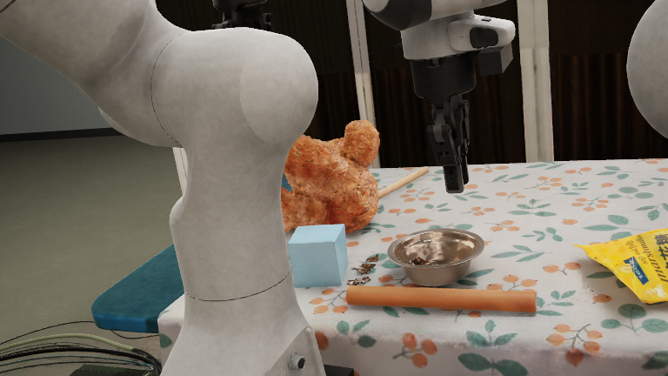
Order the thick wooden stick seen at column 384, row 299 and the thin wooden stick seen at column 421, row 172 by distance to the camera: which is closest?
the thick wooden stick
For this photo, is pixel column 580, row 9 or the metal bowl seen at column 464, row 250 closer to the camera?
the metal bowl seen at column 464, row 250
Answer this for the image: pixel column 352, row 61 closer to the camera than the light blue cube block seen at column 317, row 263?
no
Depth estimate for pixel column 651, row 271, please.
81.3 centimeters
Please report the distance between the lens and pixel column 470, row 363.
81.3 centimeters
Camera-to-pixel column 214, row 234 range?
63.6 centimeters
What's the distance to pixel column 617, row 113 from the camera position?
169.5 centimeters
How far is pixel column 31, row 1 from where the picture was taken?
48.3 centimeters
